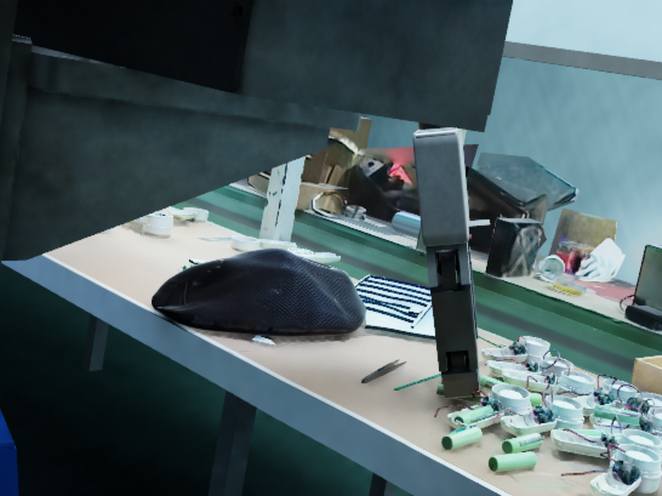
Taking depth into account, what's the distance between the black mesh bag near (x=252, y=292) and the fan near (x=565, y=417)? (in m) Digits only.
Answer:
0.398
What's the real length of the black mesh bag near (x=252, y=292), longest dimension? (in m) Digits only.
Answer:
0.261
